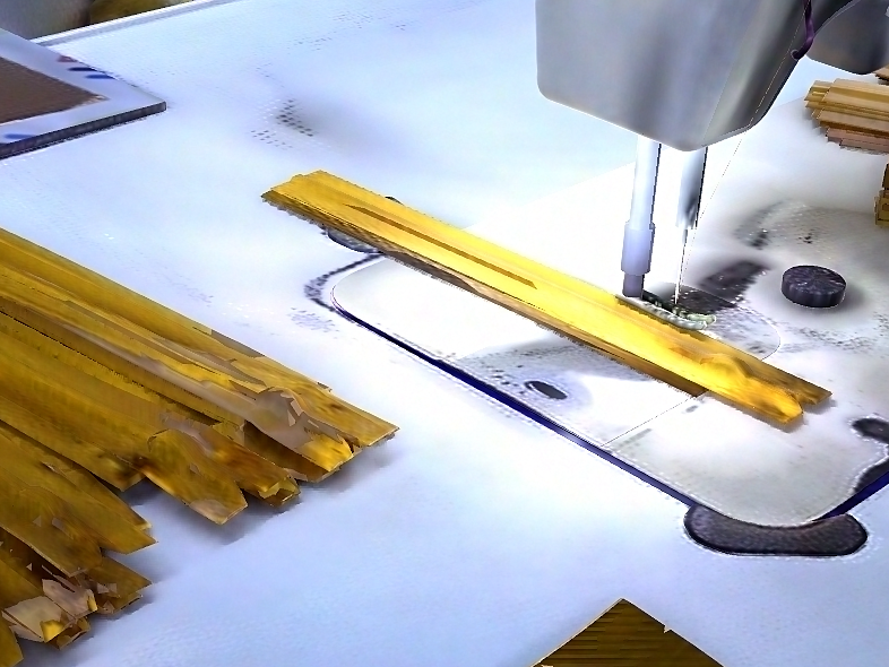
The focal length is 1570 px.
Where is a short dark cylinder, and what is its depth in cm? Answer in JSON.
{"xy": [816, 284], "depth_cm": 50.2}
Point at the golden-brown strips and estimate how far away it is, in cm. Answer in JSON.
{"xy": [69, 305], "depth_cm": 48.2}
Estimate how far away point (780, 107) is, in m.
0.65
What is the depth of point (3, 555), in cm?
37.3
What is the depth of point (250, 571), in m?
0.38
